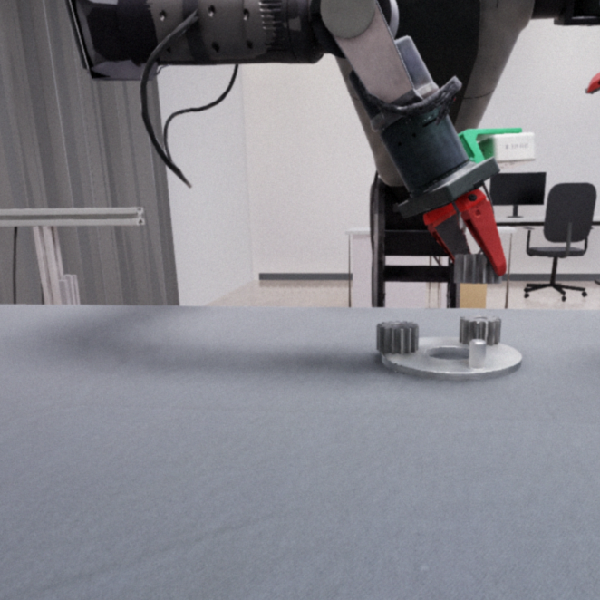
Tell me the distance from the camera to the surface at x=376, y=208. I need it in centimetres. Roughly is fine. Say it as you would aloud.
one hundred fourteen centimetres
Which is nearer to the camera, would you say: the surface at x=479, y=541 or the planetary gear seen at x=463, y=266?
the surface at x=479, y=541
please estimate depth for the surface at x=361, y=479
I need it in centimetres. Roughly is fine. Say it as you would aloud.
thirty-four centimetres
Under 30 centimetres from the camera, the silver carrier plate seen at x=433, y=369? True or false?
false
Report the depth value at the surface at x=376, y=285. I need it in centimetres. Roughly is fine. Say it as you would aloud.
one hundred fifteen centimetres
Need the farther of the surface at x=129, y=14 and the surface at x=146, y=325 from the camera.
the surface at x=146, y=325
